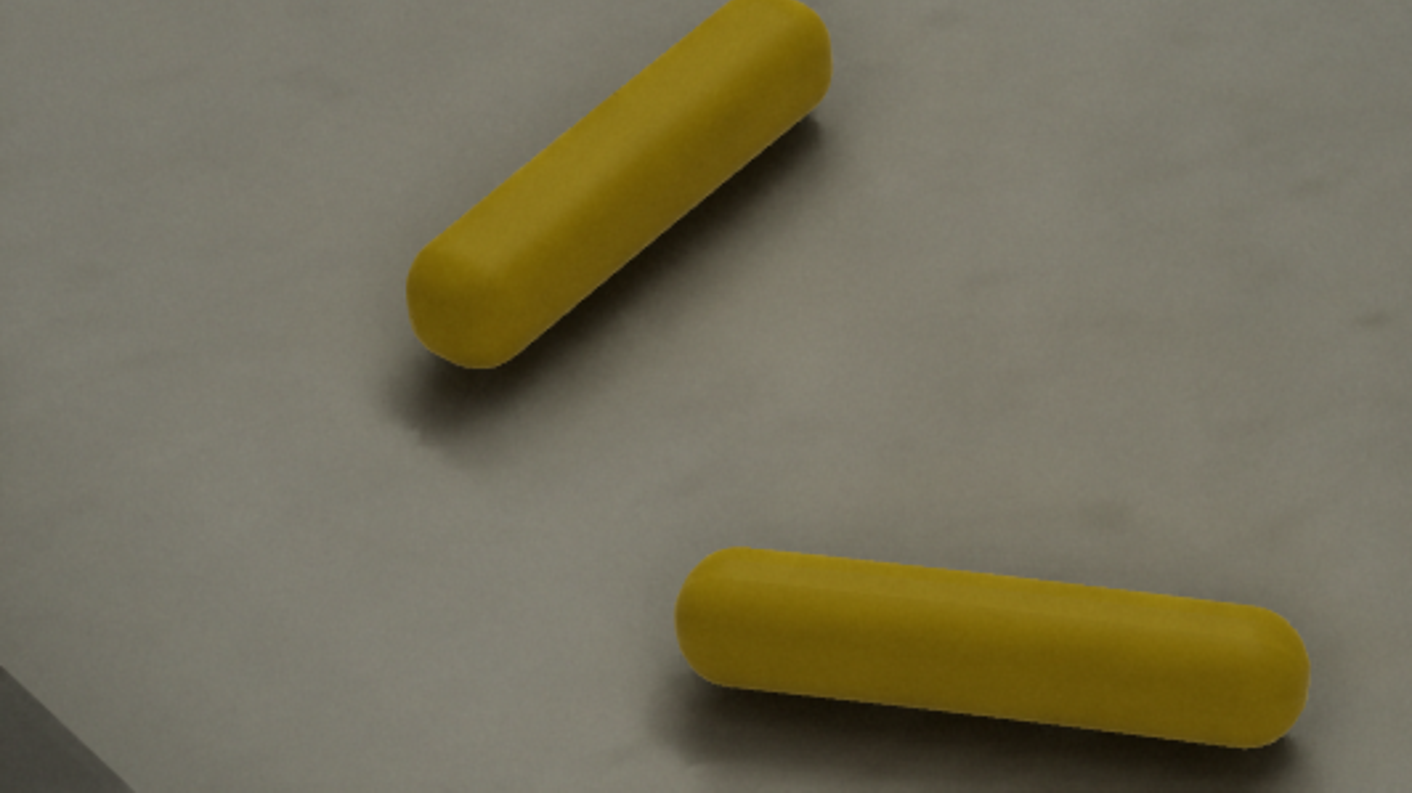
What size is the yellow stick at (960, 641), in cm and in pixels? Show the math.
Real span ~ 5.3 cm
Edge pixels: (674, 607), (1310, 684)
Span in pixels = sqrt((1310 - 674)**2 + (684 - 607)**2) = 641 px
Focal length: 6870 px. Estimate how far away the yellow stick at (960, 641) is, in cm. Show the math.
Distance = focal length * real span / span in pixels = 6870 * 5.3 / 641 = 56.8 cm
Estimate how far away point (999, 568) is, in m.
0.578
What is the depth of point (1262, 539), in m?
0.579
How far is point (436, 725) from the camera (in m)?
0.568
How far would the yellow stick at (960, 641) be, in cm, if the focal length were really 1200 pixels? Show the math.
Distance = focal length * real span / span in pixels = 1200 * 5.3 / 641 = 9.9 cm
